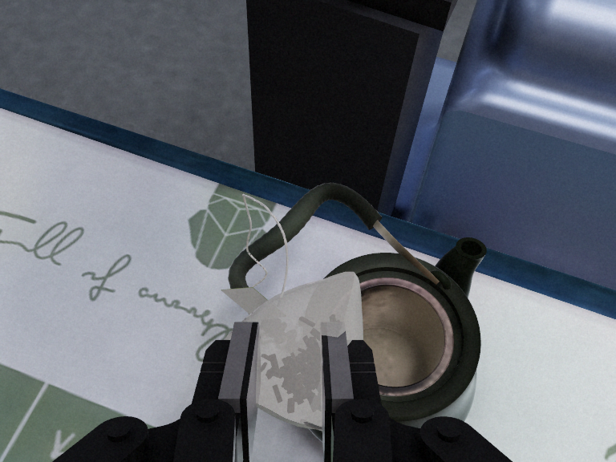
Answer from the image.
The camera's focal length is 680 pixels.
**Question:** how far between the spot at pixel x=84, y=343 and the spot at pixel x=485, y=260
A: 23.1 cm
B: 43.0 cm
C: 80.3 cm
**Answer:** A: 23.1 cm

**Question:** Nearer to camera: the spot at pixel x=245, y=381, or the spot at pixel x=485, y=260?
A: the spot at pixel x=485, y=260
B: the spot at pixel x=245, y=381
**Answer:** B: the spot at pixel x=245, y=381

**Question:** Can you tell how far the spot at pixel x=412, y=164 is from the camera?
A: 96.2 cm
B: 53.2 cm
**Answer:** A: 96.2 cm

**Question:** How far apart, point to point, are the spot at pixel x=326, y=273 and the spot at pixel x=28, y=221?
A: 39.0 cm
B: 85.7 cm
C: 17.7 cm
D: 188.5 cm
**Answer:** C: 17.7 cm

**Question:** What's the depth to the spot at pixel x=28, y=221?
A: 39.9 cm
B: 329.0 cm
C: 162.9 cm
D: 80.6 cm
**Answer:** A: 39.9 cm

